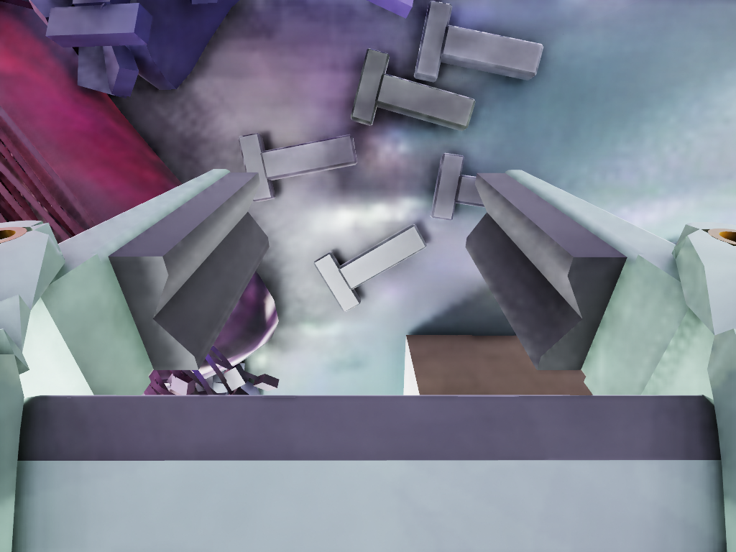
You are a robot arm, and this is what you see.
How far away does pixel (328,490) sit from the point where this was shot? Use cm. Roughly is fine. 2cm.
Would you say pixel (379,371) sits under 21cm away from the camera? Yes.
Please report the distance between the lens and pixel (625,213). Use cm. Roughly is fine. 14cm.
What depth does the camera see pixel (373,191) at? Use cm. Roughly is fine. 14cm.
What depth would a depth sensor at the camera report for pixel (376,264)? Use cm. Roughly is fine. 14cm.
